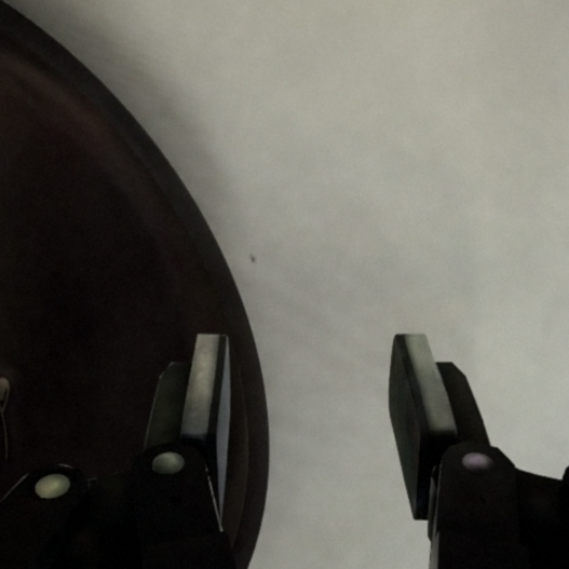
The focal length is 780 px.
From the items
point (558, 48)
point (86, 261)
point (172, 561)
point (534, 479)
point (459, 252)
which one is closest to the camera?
point (172, 561)

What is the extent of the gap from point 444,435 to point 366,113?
0.147 meters

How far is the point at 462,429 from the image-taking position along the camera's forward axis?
14.7cm

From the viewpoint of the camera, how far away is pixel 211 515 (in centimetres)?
12.1

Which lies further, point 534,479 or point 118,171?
point 118,171

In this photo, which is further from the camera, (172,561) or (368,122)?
(368,122)

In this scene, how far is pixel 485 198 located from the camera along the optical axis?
26.3 centimetres

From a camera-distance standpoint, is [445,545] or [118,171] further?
[118,171]

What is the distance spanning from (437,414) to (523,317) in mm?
143

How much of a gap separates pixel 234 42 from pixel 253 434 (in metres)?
0.129

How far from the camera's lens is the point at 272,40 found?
259mm

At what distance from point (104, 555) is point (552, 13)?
20.2cm

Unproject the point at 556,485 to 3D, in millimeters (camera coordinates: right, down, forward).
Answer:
(46, 34, 134)

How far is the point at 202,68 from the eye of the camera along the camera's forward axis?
0.267 meters

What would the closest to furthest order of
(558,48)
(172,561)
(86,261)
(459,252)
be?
(172,561), (558,48), (459,252), (86,261)

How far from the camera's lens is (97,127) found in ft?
0.896

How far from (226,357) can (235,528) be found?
12.5 cm

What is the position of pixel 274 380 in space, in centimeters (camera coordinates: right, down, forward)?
(-0.4, 3.7, 30.4)

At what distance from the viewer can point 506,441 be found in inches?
11.56

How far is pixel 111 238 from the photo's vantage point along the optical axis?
29.2cm

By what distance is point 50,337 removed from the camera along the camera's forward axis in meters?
0.313

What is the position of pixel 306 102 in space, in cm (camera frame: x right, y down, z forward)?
(0.7, -6.2, 26.4)

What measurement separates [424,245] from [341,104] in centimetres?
5.7
